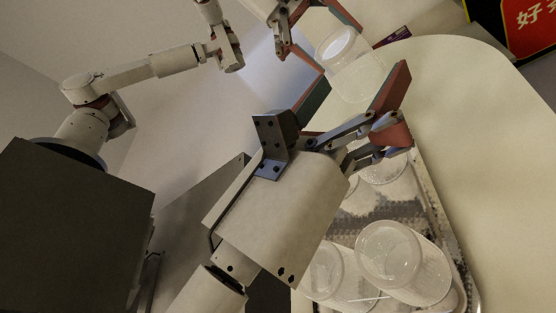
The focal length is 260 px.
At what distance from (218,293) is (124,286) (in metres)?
0.45

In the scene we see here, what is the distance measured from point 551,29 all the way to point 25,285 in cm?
120.8

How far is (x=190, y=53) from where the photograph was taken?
2.320 ft

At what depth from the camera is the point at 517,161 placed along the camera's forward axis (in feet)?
1.03

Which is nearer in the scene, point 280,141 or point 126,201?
point 280,141

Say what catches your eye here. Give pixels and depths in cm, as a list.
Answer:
- clear cup (368, 73): 38.6 cm

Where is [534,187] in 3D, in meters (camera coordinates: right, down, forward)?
(0.285, 0.034, 0.293)

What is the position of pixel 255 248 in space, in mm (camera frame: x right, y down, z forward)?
(-13, 53, 152)

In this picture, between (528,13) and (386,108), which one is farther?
(528,13)

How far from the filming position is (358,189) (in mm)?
438

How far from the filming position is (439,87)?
0.43 meters

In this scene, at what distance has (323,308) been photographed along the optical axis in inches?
14.67

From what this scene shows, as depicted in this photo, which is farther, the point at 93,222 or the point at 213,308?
the point at 93,222

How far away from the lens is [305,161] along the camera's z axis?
0.18 metres

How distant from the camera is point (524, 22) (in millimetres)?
649

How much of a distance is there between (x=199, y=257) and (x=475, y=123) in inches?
24.94

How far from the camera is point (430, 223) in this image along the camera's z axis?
342 mm

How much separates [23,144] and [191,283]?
1.718 ft
